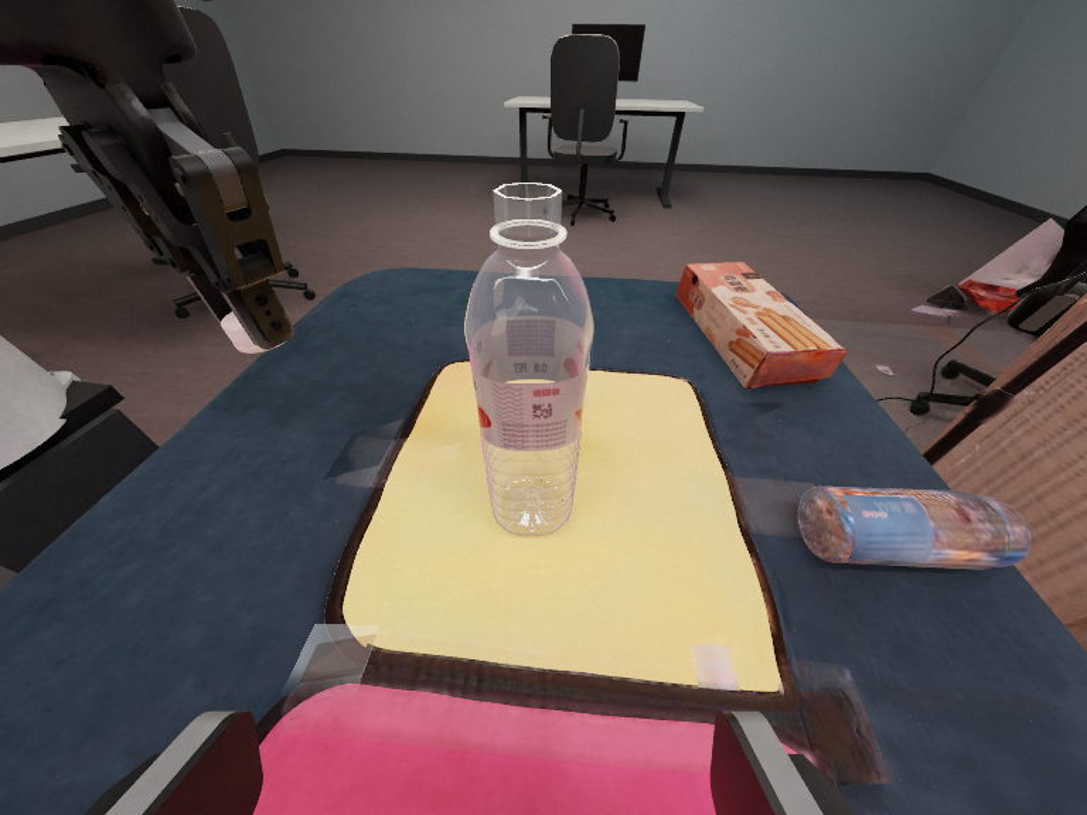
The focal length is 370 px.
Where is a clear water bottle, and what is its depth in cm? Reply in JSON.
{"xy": [515, 323], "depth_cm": 15.1}
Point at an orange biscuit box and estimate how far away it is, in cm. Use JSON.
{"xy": [767, 321], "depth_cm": 42.0}
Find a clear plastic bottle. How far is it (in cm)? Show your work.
Pixel: (920, 541)
Edges: (901, 565), (905, 489)
Size in the image = sqrt((905 - 901)**2 + (565 - 489)**2) = 76 px
Physical size ~ 5.1 cm
Depth = focal length * physical size / size in the image = 370 * 5.1 / 76 = 24.8 cm
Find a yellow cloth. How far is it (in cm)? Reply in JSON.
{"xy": [661, 590], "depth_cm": 24.9}
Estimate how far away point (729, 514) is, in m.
0.292
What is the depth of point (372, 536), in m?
0.274
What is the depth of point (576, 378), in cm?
17.4
